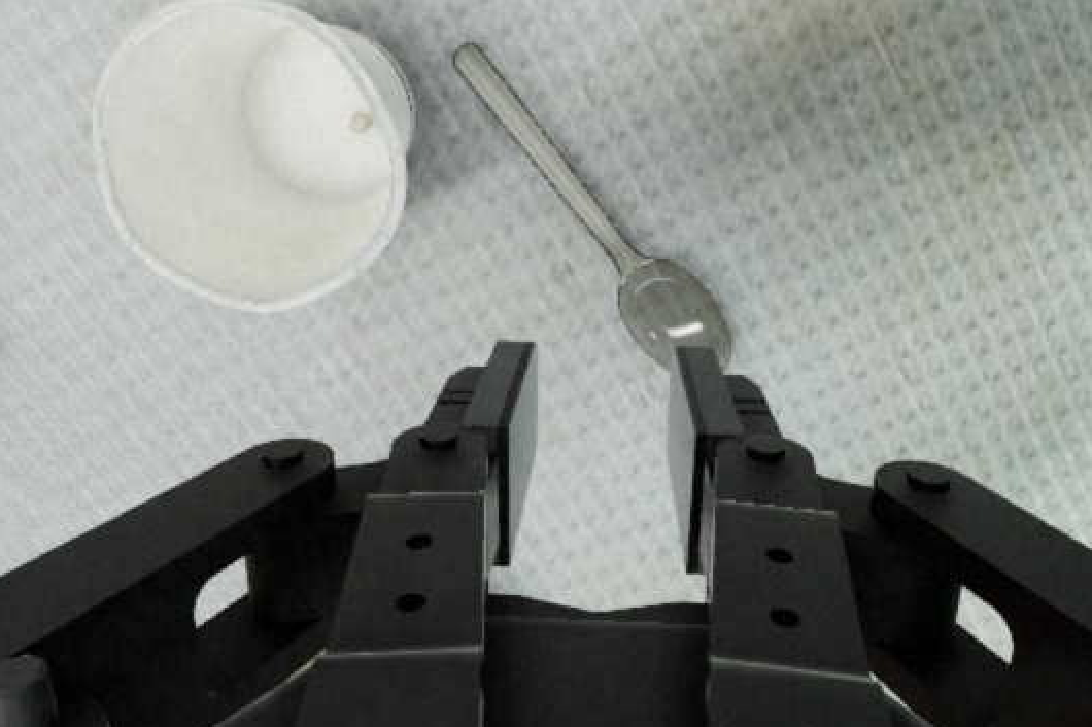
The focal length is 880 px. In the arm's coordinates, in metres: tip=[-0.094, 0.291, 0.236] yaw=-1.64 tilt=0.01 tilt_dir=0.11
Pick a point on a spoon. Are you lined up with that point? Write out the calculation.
Spoon: at (647, 303)
Going straight down, the gripper lands at: (608, 231)
Error right in the image ≈ 0.014 m
Error up in the image ≈ -0.025 m
Image right, in the arm's axes = (cos(yaw), sin(yaw)) = (cos(-1.64), sin(-1.64)) = (-0.069, -0.998)
Image up, in the arm's axes = (-sin(yaw), cos(yaw)) = (0.998, -0.069)
Move = error right × image right + error up × image up = 0.014 × (-0.069, -0.998) + (-0.025) × (0.998, -0.069) = (-0.026, -0.012) m
New position = tip + move = (-0.094, 0.291) + (-0.026, -0.012) = (-0.120, 0.279) m
Length of the move = √((-0.026)² + (-0.012)²) = 0.029 m
Lined up (within 0.02 m)? 0.029 ≥ 0.02, so no
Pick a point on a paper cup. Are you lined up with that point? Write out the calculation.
Paper cup: at (262, 124)
Going straight down, the gripper lands at: (608, 231)
Error right in the image ≈ -0.111 m
Error up in the image ≈ 0.032 m
Image right, in the arm's axes = (cos(yaw), sin(yaw)) = (cos(-1.64), sin(-1.64)) = (-0.069, -0.998)
Image up, in the arm's axes = (-sin(yaw), cos(yaw)) = (0.998, -0.069)
Move = error right × image right + error up × image up = -0.111 × (-0.069, -0.998) + 0.032 × (0.998, -0.069) = (0.040, 0.109) m
New position = tip + move = (-0.094, 0.291) + (0.040, 0.109) = (-0.054, 0.400) m
Length of the move = √(0.040² + 0.109²) = 0.116 m
Lined up (within 0.02 m)? 0.116 ≥ 0.02, so no
